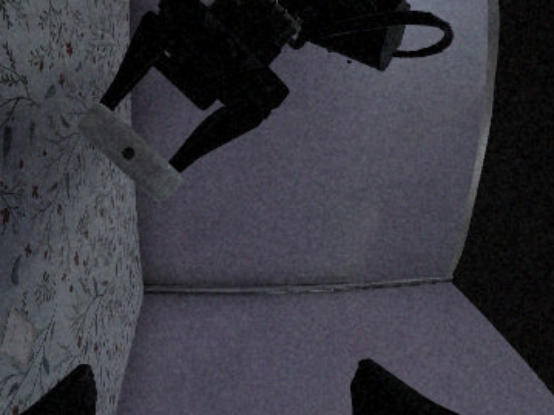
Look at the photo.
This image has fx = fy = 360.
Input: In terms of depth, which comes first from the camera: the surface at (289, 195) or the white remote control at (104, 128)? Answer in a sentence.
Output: The white remote control at (104, 128) is nearer the lens.
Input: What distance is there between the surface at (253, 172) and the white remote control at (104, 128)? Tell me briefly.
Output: Close to 71.4 cm.
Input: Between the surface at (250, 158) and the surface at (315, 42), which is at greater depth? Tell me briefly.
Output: The surface at (250, 158).
